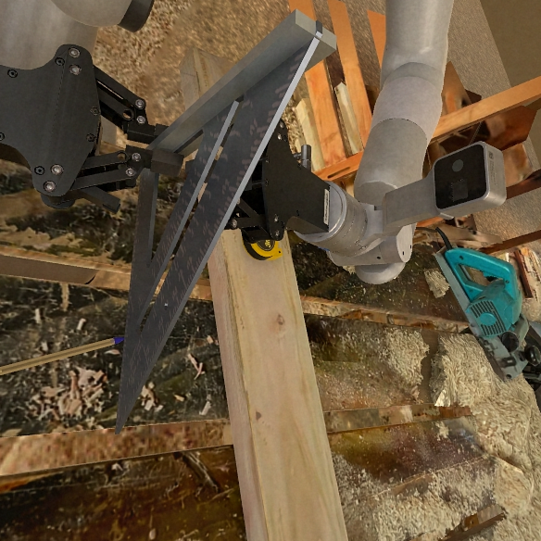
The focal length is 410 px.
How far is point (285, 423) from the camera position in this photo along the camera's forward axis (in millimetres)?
530

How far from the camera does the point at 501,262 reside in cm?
99.3

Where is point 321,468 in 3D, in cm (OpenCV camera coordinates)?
(6.9, 26.6, 54.4)

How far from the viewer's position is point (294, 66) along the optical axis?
6.20 inches

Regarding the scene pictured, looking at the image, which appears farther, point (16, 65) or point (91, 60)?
point (16, 65)

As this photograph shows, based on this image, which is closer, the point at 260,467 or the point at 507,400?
the point at 260,467

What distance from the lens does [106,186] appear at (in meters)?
0.247

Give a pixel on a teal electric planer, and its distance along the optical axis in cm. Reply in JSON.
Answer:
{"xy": [484, 318], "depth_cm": 97.9}

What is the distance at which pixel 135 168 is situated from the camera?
9.52 inches

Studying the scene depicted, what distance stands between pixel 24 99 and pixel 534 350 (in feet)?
3.820

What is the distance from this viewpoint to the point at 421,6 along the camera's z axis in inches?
20.51

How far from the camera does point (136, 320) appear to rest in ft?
0.859

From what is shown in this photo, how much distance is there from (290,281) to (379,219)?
0.259 meters

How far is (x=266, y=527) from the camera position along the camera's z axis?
467 millimetres

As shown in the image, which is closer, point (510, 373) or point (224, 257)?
point (224, 257)

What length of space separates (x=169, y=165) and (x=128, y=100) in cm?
4.4

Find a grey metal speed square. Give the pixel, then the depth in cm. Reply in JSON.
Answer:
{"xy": [270, 82], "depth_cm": 17.0}

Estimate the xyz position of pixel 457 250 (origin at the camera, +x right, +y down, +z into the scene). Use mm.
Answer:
(483, -51, 1049)

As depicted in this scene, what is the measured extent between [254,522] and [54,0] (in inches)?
27.64
